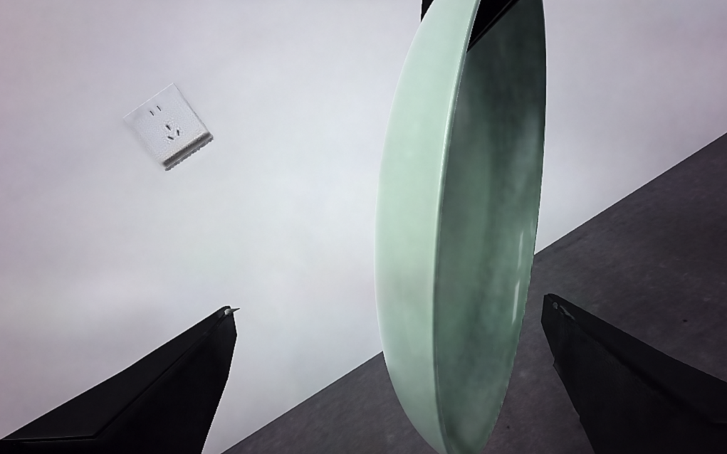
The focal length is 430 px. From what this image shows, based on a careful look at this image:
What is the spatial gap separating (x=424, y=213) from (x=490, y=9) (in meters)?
0.085

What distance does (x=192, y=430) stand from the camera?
101 mm

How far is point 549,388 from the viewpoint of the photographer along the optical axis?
495mm

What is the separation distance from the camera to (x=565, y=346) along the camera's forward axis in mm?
109

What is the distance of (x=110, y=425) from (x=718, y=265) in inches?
24.87

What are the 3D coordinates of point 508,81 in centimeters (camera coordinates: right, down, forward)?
(7.8, -7.8, 23.1)

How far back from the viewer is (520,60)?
22.4 centimetres

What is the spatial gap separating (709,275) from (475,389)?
45.3 centimetres

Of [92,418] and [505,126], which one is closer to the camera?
[92,418]

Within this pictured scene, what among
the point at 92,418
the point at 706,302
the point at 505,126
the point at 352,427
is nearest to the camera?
the point at 92,418

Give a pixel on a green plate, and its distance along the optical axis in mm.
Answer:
[486,96], 222 mm

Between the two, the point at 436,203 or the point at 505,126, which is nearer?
the point at 436,203

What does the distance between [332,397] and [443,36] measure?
2.320 ft

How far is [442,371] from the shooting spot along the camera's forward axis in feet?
0.648

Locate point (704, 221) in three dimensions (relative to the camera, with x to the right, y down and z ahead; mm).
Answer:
(458, -7, 582)

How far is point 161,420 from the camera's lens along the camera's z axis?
8.9 cm

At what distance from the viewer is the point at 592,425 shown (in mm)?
99

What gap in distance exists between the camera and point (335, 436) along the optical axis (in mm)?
634
